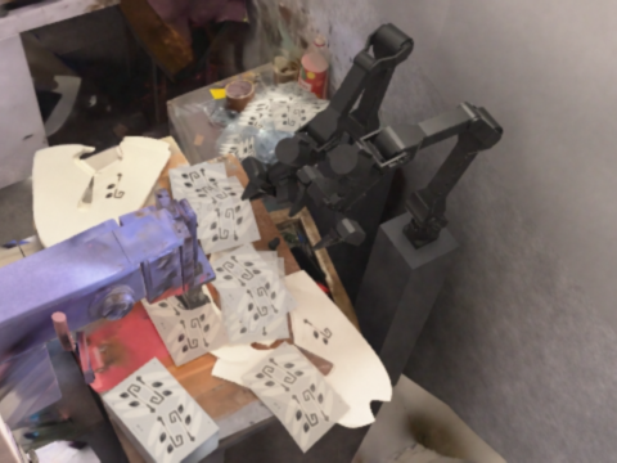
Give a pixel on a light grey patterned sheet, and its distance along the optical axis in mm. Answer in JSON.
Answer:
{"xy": [211, 208], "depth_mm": 2041}

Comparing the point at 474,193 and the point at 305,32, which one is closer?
the point at 474,193

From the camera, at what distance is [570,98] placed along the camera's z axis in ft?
5.54

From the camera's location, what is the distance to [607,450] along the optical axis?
196.8 centimetres

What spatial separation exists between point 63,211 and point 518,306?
1.10m

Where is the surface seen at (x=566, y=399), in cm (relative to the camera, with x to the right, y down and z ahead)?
(59.5, 38.8, 205.2)

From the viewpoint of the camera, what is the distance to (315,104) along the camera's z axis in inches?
105.90

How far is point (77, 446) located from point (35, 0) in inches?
53.01

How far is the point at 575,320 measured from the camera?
191.5 cm

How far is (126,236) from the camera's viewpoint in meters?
1.69

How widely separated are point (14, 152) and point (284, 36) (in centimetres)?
106.7

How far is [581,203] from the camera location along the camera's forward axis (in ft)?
5.78

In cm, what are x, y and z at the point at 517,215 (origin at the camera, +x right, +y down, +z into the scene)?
(46.7, -3.6, 198.4)

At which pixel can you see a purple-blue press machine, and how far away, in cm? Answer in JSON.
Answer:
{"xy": [90, 272], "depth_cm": 164.2}

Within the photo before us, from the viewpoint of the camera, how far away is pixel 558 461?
2177 millimetres

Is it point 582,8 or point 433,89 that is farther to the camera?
point 433,89

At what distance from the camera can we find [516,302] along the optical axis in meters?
2.11

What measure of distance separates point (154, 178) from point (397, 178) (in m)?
0.70

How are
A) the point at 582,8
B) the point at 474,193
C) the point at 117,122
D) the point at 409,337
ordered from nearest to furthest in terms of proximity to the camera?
the point at 582,8 → the point at 474,193 → the point at 409,337 → the point at 117,122
